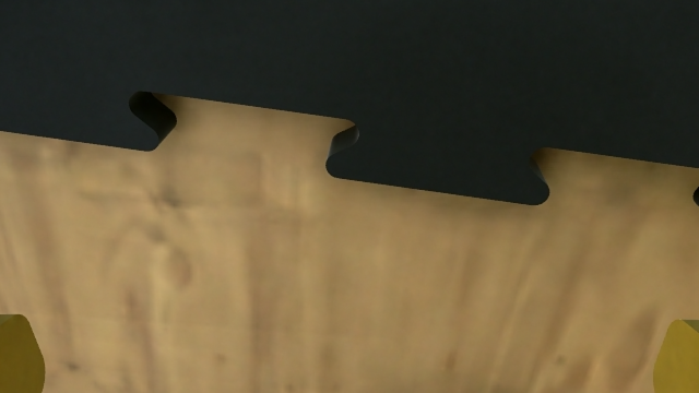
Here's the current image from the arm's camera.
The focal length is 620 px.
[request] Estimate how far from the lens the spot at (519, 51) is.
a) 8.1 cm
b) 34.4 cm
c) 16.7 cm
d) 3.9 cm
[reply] c
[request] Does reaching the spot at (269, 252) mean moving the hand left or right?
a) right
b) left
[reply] b
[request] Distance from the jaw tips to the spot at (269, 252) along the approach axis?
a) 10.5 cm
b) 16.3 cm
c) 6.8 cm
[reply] a
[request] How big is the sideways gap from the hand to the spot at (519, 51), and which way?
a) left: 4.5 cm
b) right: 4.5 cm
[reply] b
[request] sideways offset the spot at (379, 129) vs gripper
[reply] right: 0.8 cm
